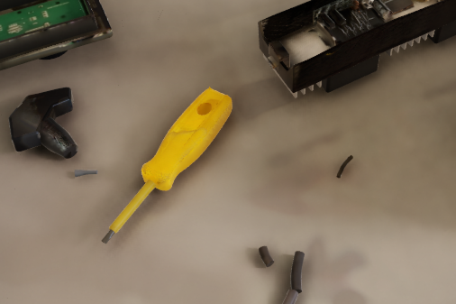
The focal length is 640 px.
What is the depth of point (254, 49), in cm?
44.8
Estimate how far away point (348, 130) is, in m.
0.402
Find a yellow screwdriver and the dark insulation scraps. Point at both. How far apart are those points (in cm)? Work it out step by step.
Yellow screwdriver: at (187, 142), depth ~ 37.0 cm
Dark insulation scraps: at (296, 261), depth ~ 33.6 cm
Difference in the image plane ~ 8.7 cm
Depth difference = 37.0 - 33.6 = 3.4 cm
Distance = sqrt(difference in the image plane**2 + depth difference**2) = sqrt(8.7**2 + 3.4**2) = 9.3 cm
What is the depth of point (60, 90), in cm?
40.1
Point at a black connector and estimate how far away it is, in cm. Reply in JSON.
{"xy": [40, 107], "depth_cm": 38.8}
